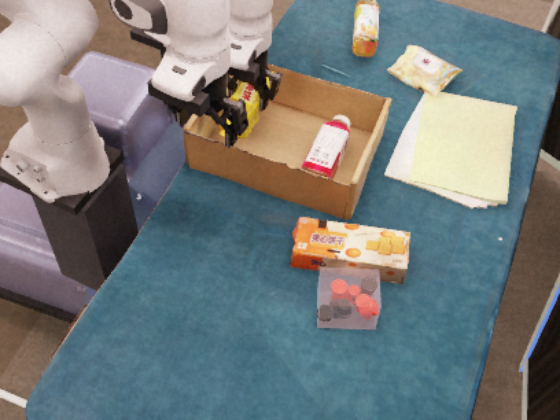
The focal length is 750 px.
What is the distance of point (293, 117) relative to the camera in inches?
66.89

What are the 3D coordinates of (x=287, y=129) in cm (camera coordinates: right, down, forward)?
(1.7, -17.9, 167.6)

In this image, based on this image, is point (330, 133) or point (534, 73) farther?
point (534, 73)

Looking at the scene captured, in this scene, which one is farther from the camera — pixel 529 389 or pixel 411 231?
pixel 529 389

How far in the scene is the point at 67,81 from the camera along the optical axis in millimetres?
1394

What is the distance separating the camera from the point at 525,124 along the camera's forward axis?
1.712m

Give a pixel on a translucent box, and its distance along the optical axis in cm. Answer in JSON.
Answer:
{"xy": [361, 298], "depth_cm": 132.7}

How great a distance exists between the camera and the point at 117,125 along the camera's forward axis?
5.399 ft

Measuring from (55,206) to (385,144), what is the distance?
71.7cm

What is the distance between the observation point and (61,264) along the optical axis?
179.7 centimetres

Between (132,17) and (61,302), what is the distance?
3.724 ft

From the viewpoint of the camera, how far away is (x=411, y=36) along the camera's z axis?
1.884 metres

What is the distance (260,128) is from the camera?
5.499 feet

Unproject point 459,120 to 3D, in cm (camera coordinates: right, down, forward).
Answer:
(40.9, -20.5, 170.1)

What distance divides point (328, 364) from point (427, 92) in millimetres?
735

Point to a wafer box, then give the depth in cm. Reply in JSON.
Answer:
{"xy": [310, 238], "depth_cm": 144.2}

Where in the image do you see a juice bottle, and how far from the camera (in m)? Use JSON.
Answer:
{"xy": [321, 162], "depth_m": 1.538}

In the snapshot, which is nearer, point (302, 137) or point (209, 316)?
point (209, 316)

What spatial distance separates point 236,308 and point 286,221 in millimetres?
221

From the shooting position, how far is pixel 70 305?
1.980m
